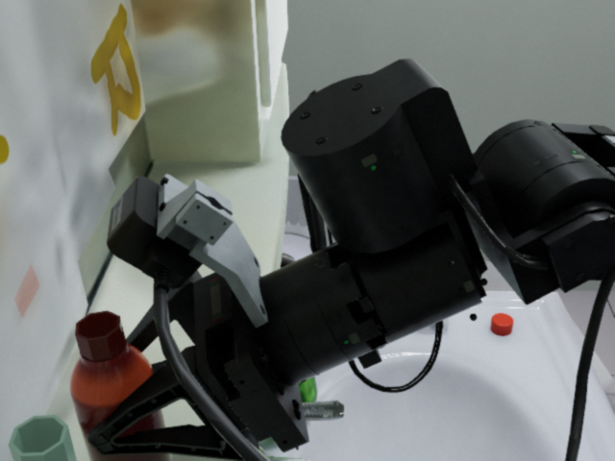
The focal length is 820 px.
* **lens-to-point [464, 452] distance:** 100.7 centimeters.
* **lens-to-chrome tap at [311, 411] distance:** 68.0 centimeters.
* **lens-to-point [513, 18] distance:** 199.6 centimeters.
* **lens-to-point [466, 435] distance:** 101.2 centimeters.
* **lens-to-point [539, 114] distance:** 212.8 centimeters.
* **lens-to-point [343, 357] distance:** 40.0 centimeters.
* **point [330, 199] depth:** 35.4 centimeters.
